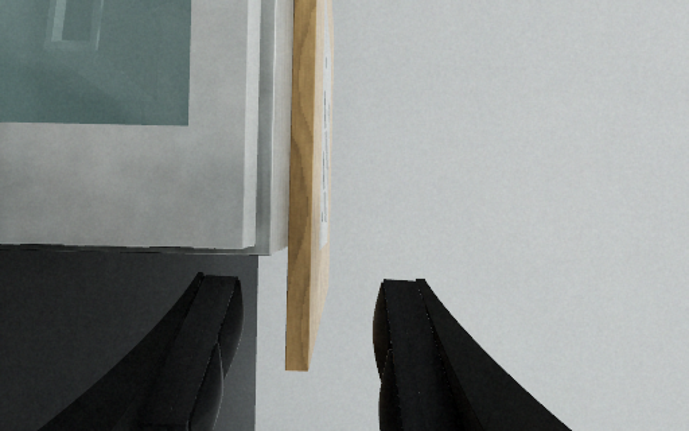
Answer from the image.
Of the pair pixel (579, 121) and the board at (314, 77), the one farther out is pixel (579, 121).
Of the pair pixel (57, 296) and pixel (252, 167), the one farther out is pixel (57, 296).
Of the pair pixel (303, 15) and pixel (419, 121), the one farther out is pixel (419, 121).
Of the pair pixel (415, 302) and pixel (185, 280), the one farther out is pixel (185, 280).
